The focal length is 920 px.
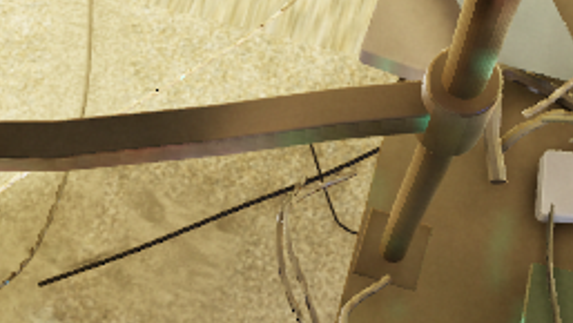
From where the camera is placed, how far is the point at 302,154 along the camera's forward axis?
158.1 cm

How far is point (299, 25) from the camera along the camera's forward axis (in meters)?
1.667

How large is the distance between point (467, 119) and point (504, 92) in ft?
1.232

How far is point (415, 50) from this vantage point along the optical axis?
2.617ft

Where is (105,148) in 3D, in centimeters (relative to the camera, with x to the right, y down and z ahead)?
(-8.9, -0.7, 45.5)

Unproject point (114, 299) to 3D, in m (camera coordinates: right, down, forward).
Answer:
(-0.279, 0.225, 1.493)

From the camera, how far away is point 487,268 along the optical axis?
75.9 centimetres

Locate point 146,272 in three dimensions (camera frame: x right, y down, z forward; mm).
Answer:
(-231, 183, 1508)

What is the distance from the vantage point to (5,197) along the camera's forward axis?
1552 mm

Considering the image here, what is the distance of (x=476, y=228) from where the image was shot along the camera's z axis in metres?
0.771

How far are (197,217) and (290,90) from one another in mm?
283

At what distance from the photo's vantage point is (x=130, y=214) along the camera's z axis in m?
1.542

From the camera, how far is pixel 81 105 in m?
1.604

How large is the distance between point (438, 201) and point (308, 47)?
0.909 m

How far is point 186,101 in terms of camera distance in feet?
5.296
